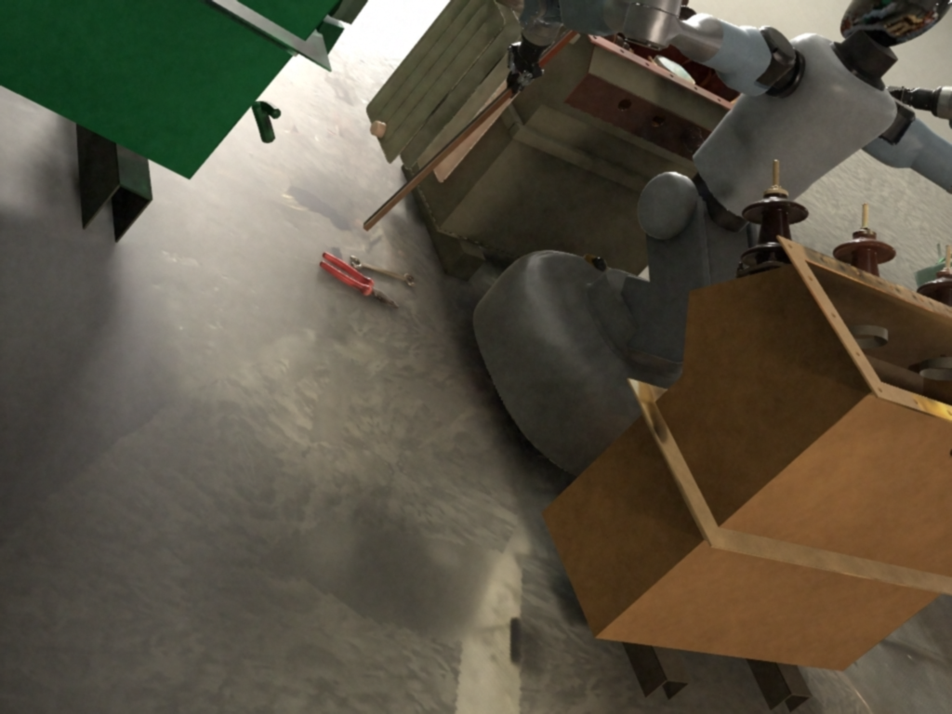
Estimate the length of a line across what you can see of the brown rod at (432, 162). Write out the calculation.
Real size ≈ 46.2 cm
Opposite edges: (363, 228), (512, 89)
Size in pixels = sqrt((512 - 363)^2 + (228 - 89)^2) = 204 px
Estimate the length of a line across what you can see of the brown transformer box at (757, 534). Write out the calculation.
Real size ≈ 90.0 cm
Opposite edges: (661, 685), (916, 289)
Size in pixels = sqrt((916 - 661)^2 + (685 - 289)^2) = 471 px
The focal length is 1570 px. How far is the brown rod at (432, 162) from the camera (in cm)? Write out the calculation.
Depth = focal length * real size / size in pixels = 1570 * 46.2 / 204 = 355.6 cm
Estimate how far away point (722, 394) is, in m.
2.835
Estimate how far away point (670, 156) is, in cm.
368.4
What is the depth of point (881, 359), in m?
3.335
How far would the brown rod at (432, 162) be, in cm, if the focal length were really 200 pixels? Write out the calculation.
Depth = focal length * real size / size in pixels = 200 * 46.2 / 204 = 45.3 cm
